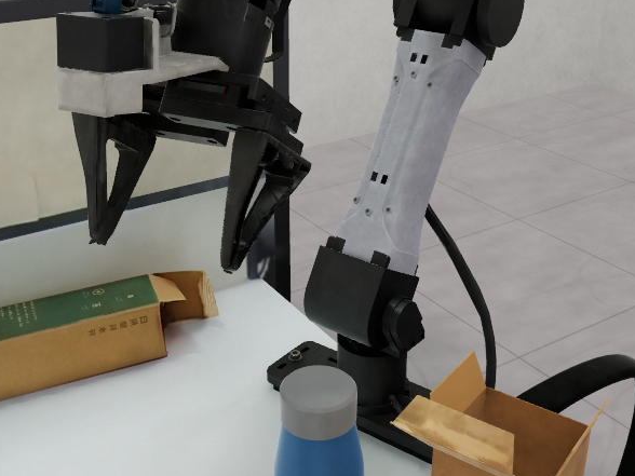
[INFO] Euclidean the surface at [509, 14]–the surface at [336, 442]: 15 in
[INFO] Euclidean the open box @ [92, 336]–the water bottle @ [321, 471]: 15 in
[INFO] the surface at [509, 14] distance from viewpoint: 27 in
